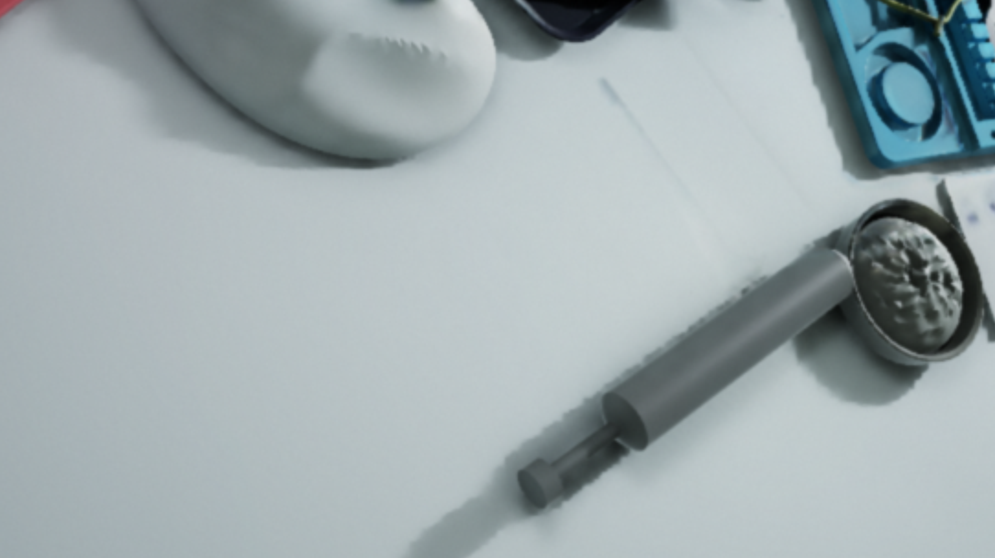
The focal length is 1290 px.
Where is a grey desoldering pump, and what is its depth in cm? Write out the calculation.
Pixel: (636, 399)
Edges: (666, 349), (705, 403)
Size in pixels = √((705 − 666)² + (403 − 349)²) = 67 px
True size ≈ 1.9 cm
Distance = focal length × true size ÷ size in pixels = 1290 × 1.9 ÷ 67 = 36.6 cm
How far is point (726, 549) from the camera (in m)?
0.374
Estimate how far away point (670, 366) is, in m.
0.370
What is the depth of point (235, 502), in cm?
32.8
